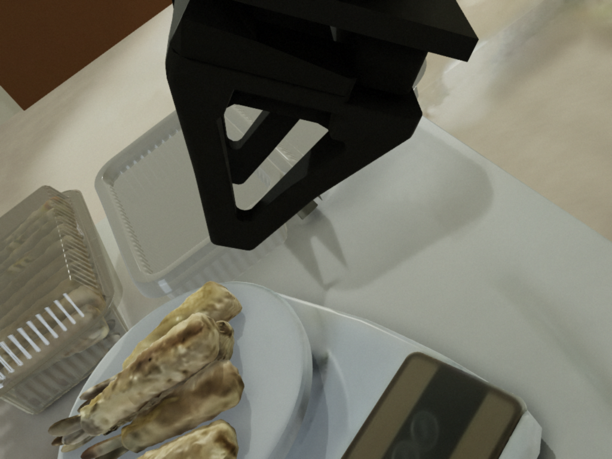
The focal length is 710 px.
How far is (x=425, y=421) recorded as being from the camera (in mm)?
304

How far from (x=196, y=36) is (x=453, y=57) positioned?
0.06 meters

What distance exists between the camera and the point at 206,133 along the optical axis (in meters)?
0.19

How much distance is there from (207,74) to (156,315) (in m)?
0.26

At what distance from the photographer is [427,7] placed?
6.47 inches

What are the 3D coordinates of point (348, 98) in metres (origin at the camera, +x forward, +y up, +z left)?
(0.180, 0.033, -0.011)

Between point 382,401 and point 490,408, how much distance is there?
0.05 m

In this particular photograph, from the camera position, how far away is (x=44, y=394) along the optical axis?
45.9 cm

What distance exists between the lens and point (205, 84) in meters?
0.17

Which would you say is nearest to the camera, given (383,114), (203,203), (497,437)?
(383,114)

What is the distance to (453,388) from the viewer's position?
1.014 feet

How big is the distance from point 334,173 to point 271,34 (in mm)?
45

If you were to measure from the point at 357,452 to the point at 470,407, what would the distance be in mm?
52

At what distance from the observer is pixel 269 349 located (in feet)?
1.15

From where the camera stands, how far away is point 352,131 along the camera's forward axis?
188 mm

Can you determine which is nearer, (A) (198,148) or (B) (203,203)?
(A) (198,148)

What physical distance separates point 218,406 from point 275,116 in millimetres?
148

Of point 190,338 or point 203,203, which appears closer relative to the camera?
point 203,203

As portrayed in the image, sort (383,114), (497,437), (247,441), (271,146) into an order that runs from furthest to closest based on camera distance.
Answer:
1. (247,441)
2. (497,437)
3. (271,146)
4. (383,114)

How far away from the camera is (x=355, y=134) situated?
0.19 meters

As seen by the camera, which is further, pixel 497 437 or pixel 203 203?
pixel 497 437

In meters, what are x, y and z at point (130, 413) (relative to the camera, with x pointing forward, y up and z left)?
(0.342, -0.088, 0.084)

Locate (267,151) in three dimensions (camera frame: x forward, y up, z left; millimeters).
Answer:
(254, 28, 14)
